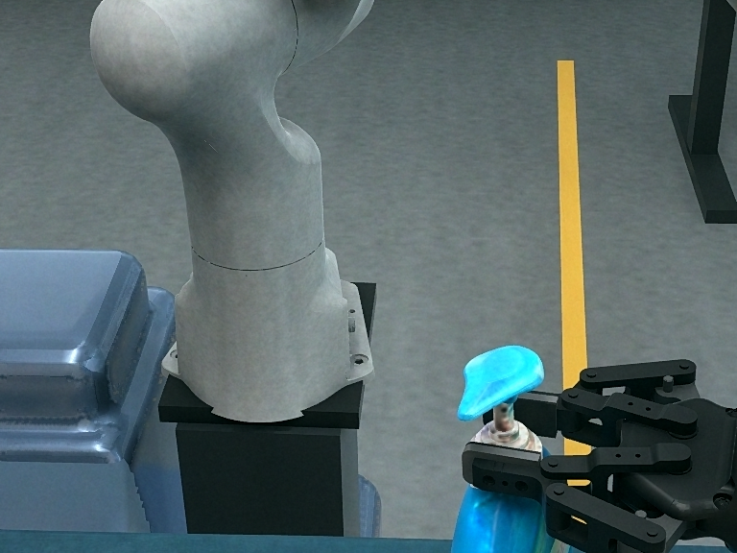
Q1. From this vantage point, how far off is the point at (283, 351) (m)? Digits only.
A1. 1.091

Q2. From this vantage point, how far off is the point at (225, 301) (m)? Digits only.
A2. 1.071

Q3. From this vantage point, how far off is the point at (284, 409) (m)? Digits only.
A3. 1.109

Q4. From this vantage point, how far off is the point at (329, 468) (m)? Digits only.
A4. 1.132

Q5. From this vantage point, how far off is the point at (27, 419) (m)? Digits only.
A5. 1.193

